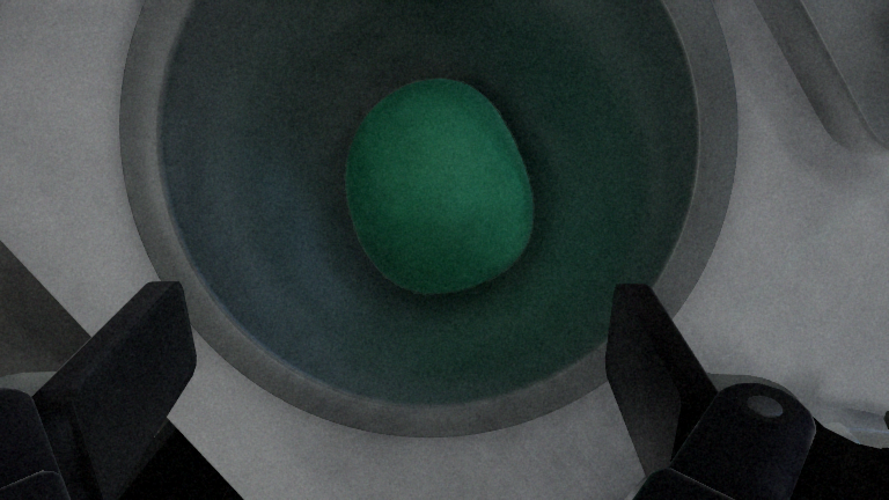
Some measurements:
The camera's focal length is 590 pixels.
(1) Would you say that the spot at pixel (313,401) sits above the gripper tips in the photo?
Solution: no
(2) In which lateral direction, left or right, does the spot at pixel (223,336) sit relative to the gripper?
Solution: left
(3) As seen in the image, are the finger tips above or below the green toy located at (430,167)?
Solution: below
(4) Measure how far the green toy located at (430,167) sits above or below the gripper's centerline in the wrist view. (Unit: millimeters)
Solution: up: 19
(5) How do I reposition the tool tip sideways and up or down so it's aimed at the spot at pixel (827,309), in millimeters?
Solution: right: 120 and down: 23
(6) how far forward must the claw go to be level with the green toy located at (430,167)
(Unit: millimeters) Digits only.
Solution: 38
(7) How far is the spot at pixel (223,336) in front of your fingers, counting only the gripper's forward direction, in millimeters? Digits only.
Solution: 28
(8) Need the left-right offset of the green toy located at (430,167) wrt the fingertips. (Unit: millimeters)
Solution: right: 4
